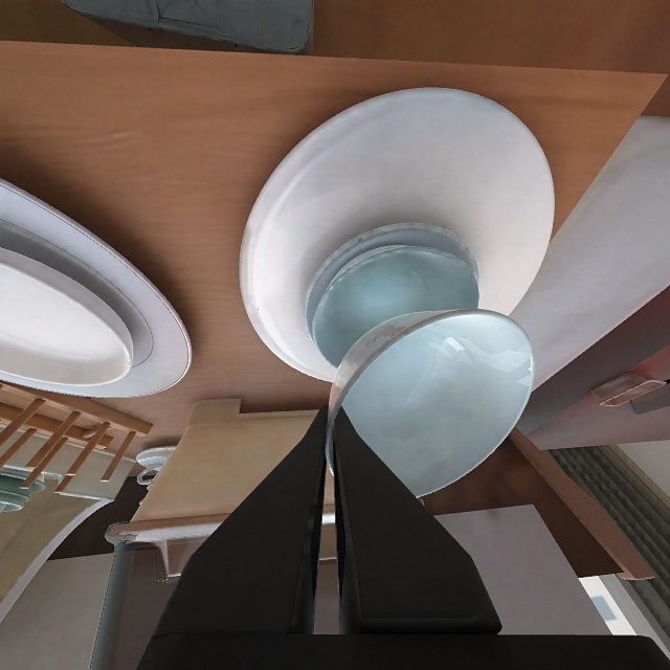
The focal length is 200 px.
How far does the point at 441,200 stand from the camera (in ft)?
0.471

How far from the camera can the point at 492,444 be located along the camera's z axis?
0.410ft

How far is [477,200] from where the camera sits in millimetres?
143

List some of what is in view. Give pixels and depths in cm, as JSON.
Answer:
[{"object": "wooden plate rack", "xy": [46, 426], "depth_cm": 31.8}, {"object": "light blue bowl", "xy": [479, 388], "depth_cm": 13.4}]

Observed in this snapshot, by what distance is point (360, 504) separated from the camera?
4.2cm

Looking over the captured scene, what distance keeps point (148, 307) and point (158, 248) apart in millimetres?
52

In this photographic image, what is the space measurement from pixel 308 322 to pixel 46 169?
195 mm

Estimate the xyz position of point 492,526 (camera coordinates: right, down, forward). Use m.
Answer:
(0.365, 0.442, 0.473)

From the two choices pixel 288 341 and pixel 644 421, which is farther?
pixel 644 421

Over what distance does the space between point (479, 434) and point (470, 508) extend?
22.76 inches

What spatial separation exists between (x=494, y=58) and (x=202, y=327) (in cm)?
113.3

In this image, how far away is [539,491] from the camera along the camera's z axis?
0.534 m

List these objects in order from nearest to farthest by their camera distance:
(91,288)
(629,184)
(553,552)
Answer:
(91,288) < (629,184) < (553,552)

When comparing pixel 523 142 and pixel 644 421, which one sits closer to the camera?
pixel 523 142

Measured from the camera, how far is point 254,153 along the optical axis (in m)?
0.134

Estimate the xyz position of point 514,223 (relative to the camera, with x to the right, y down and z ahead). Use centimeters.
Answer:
(13.5, -8.4, 15.3)

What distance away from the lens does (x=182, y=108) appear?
0.390 ft

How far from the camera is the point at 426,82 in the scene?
11.9cm
